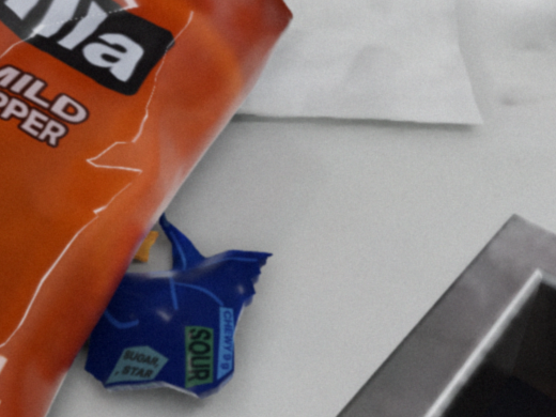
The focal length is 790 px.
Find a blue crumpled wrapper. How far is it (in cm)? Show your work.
Pixel: (166, 309)
Opposite edges: (114, 292), (233, 339)
Span in the image = √((233 - 114)² + (339 - 292)²) = 128 px
Real span ≈ 3.1 cm
Depth = focal length · real span / span in the image = 790 · 3.1 / 128 = 19.1 cm
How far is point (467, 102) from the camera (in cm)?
27.9
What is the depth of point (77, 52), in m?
0.185
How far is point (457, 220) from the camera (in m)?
0.236
